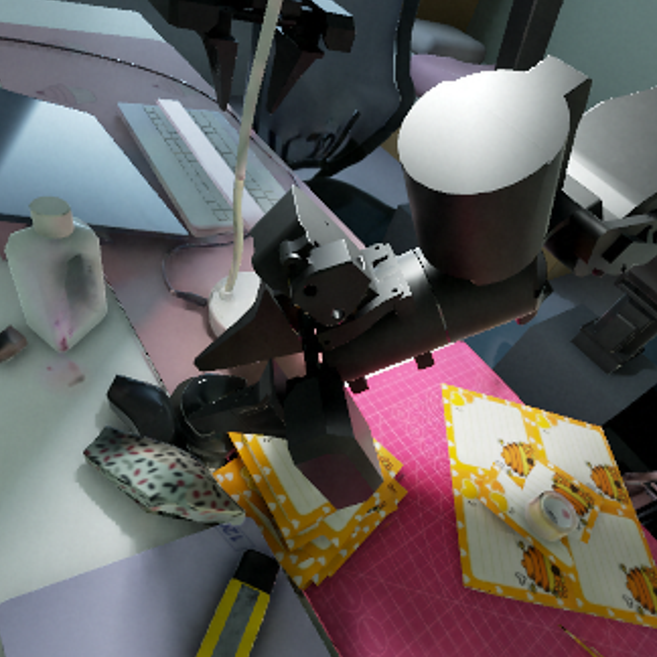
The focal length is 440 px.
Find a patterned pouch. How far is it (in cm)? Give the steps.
Location: (177, 471)
Edge pixels: (83, 453), (239, 505)
Size in pixels = sqrt((239 - 83)^2 + (505 - 453)^2) = 164 px
Physical size: about 10.8 cm
Distance from the camera = focal length * physical size / size in pixels = 440 * 10.8 / 164 = 29.0 cm
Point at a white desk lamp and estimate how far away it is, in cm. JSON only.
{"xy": [234, 299], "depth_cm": 40.3}
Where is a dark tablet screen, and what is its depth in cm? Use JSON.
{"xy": [23, 163], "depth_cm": 40.0}
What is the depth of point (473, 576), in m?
0.32
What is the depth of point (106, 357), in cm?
36.0
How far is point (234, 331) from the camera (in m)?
0.28
